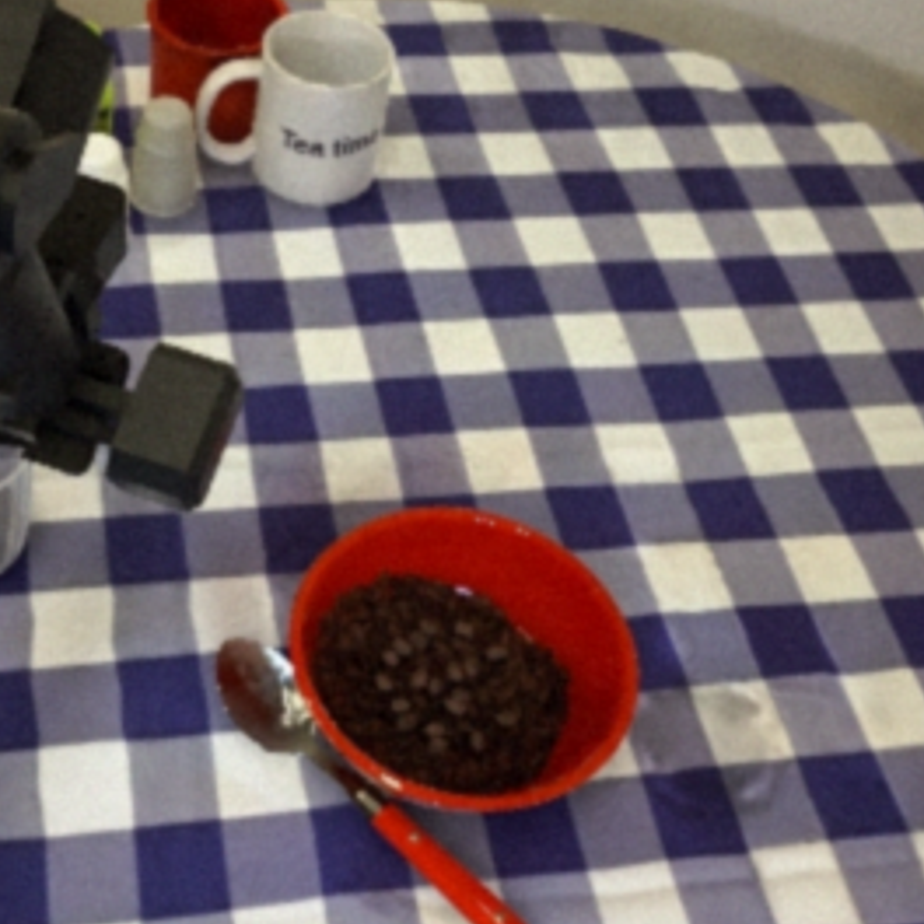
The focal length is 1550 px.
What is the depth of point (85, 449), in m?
0.66
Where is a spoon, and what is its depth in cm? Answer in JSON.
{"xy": [250, 705], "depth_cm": 74.6}
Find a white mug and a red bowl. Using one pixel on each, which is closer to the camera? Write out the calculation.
White mug: at (327, 166), depth ~ 97.6 cm
Red bowl: at (432, 544), depth ~ 77.8 cm
Depths: 77.8 < 97.6
Closer: red bowl
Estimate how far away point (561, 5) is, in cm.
132.6
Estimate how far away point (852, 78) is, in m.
1.26
